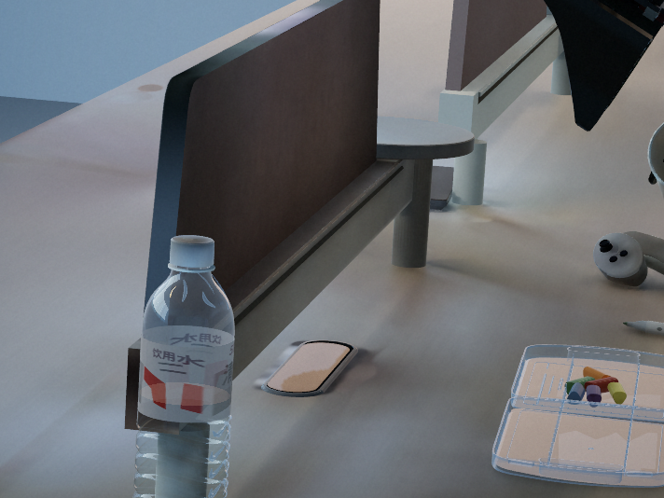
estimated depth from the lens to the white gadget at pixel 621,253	2.98 meters
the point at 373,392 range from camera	2.47 meters
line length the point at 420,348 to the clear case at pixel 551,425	0.29 meters
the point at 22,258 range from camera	2.92 meters
